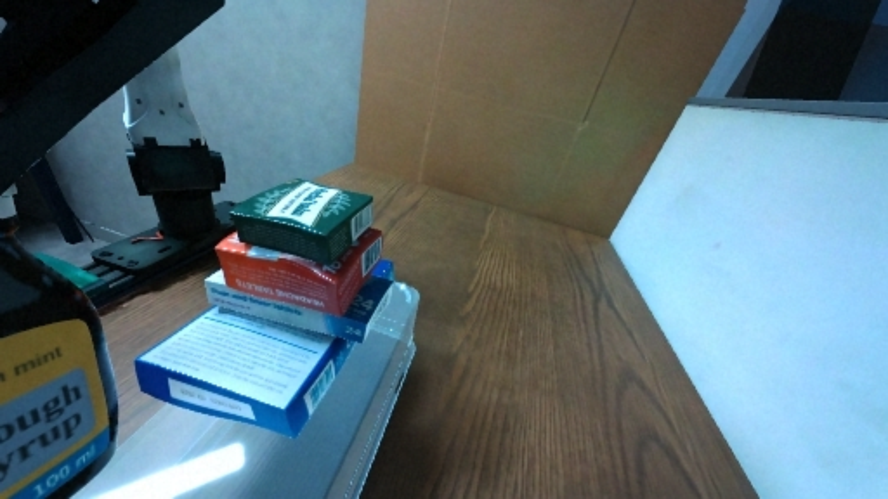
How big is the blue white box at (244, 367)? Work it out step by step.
Real span: about 10.8 cm
Edge pixels: (158, 344), (327, 390)
Span in pixels = sqrt((327 - 158)^2 + (390 - 344)^2) = 175 px
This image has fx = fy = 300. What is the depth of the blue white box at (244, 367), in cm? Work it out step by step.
Distance from the camera = focal length * real span / span in pixels = 300 * 10.8 / 175 = 18.5 cm
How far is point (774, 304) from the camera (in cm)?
36.4
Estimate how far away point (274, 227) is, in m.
0.174
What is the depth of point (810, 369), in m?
0.309
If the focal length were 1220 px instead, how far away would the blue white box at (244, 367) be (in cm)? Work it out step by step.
Distance from the camera = focal length * real span / span in pixels = 1220 * 10.8 / 175 = 75.3 cm
